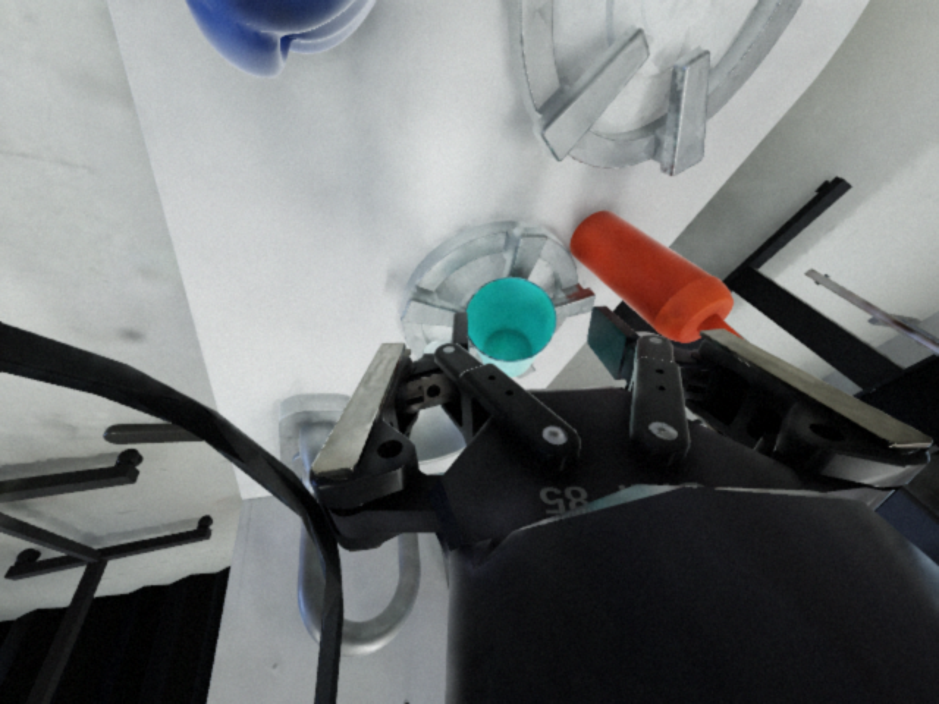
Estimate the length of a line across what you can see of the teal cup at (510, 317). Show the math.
Real size ≈ 5.1 cm
Edges: (479, 356), (538, 285)
Size in the image = √((538 − 479)² + (356 − 285)²) = 92 px
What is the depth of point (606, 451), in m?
0.076
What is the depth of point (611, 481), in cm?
6.9
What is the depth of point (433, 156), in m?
0.147
